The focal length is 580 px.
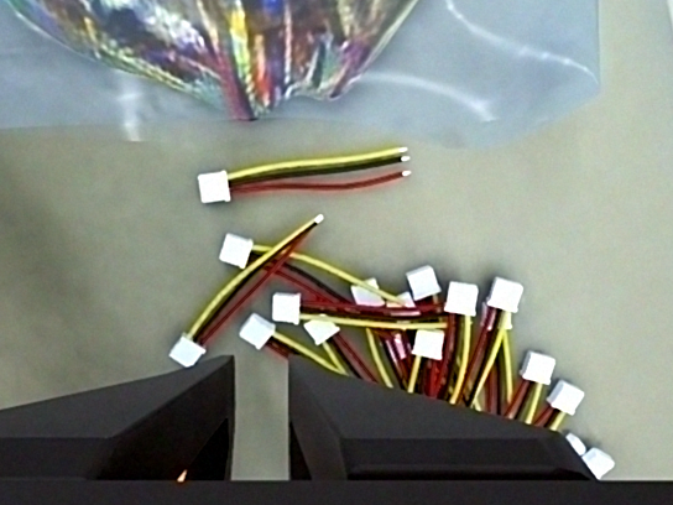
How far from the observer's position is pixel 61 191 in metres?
0.133

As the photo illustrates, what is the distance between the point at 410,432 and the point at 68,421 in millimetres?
29

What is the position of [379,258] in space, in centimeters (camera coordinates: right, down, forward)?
(0.9, 0.1, 14.7)

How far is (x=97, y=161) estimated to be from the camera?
13.2cm

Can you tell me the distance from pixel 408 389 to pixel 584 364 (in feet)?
0.157

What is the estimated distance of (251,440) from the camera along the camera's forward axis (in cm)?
15.8

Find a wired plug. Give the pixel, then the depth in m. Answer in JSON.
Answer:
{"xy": [541, 364], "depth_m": 0.157}

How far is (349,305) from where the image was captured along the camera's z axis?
0.466 ft

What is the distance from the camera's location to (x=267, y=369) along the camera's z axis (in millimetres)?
153

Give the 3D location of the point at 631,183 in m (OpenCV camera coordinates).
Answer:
(0.070, -0.018, 0.149)

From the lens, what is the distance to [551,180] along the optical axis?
0.481ft

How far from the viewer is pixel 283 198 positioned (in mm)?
140

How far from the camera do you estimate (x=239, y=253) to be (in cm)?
13.9
